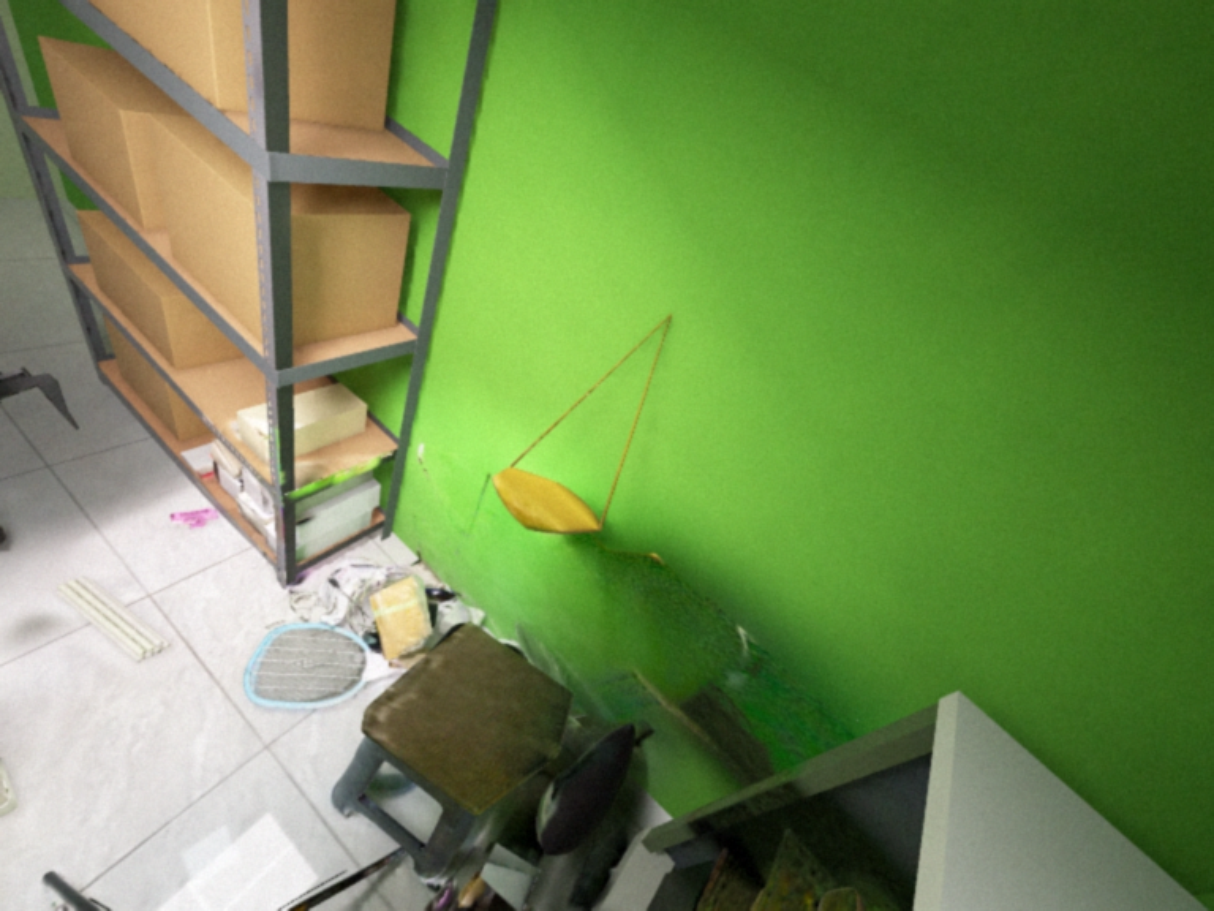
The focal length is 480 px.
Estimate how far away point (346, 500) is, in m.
1.322
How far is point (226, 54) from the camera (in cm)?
66.1
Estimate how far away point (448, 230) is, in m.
0.923
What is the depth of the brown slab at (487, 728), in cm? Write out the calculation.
Real size ≈ 30.4 cm
Opposite edges: (408, 670), (541, 767)
Apparent size = sqrt((541 - 408)^2 + (767 - 670)^2) = 165 px
Depth = focal length * real size / apparent size = 480 * 30.4 / 165 = 88.4 cm
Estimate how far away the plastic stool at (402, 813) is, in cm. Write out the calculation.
Real size ≈ 27.3 cm
Opposite edges: (344, 772), (456, 851)
Apparent size = sqrt((456 - 344)^2 + (851 - 772)^2) = 137 px
Depth = focal length * real size / apparent size = 480 * 27.3 / 137 = 95.6 cm
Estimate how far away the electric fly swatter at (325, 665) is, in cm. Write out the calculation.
Real size ≈ 20.5 cm
Opposite edges: (325, 625), (325, 706)
Apparent size = 706 - 625 = 81 px
Depth = focal length * real size / apparent size = 480 * 20.5 / 81 = 121.5 cm
